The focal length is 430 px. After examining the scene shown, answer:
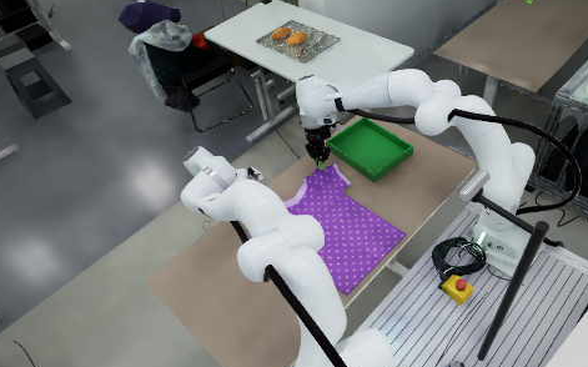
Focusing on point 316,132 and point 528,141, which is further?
point 528,141

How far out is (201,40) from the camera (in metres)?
3.15

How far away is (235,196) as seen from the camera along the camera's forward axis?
3.606ft

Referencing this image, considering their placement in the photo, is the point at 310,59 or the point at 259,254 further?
the point at 310,59

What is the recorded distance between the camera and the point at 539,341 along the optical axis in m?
1.31

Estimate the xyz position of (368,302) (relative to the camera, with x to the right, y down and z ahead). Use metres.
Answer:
(0.405, 0.643, 2.279)

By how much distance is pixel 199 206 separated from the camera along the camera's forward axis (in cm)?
124.0

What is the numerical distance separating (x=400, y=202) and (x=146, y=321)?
1.61 meters

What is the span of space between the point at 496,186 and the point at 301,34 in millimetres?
1593

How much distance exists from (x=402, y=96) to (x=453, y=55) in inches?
51.51

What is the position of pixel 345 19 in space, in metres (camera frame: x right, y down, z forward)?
(0.342, -1.084, 2.859)

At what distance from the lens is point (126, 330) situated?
2.40 meters

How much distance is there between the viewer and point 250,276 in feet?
3.30

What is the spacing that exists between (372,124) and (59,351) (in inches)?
79.80

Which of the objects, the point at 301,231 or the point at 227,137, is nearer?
the point at 301,231

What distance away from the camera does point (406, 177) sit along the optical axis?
5.547 feet

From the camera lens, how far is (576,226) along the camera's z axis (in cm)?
238.8
